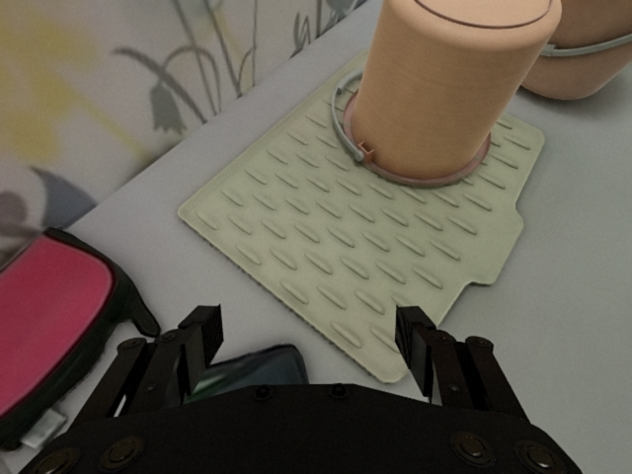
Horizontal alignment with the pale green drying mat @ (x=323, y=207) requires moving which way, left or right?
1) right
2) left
1

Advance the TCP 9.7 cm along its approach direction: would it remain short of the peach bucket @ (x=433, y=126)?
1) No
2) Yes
2

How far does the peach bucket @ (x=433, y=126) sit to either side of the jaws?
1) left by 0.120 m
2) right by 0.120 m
2

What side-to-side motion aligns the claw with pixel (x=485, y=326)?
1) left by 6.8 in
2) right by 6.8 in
2

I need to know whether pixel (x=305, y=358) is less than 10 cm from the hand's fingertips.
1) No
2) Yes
1

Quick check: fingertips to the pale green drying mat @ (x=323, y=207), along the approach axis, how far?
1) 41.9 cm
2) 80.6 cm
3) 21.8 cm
3

